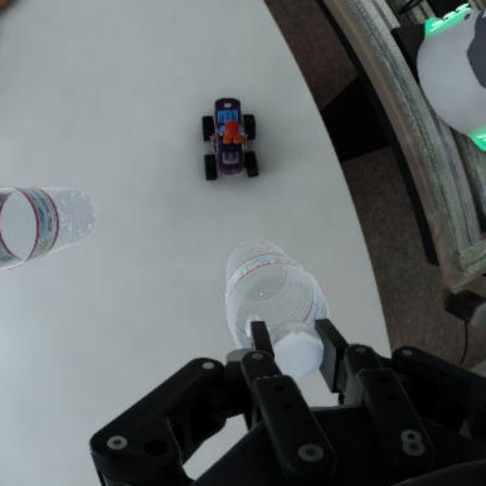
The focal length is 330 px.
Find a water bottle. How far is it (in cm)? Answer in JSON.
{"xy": [249, 295], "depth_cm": 17.9}
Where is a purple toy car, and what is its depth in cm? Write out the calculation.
Pixel: (234, 161)
Opposite edges: (202, 140), (255, 136)
Size in the image = sqrt((255 - 202)**2 + (140 - 136)**2) = 53 px
Real size ~ 5.2 cm
Distance = focal length * real size / size in the image = 330 * 5.2 / 53 = 32.4 cm
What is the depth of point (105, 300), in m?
0.37
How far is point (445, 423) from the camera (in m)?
0.09
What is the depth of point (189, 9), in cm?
29.5
